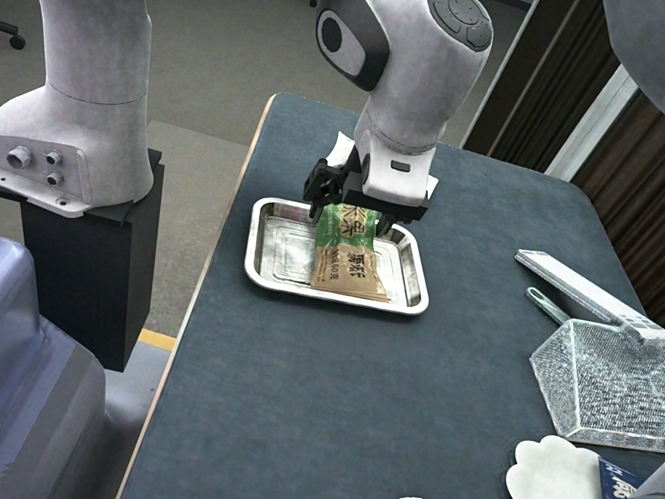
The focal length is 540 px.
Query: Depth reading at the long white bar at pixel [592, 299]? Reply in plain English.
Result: Looks like 72.7 centimetres.
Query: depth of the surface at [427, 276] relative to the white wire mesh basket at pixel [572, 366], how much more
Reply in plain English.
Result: Roughly 13.6 centimetres.
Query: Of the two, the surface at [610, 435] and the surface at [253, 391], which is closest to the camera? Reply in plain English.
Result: The surface at [253, 391] is in front.
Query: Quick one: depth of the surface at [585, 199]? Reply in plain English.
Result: Close to 110.9 centimetres.
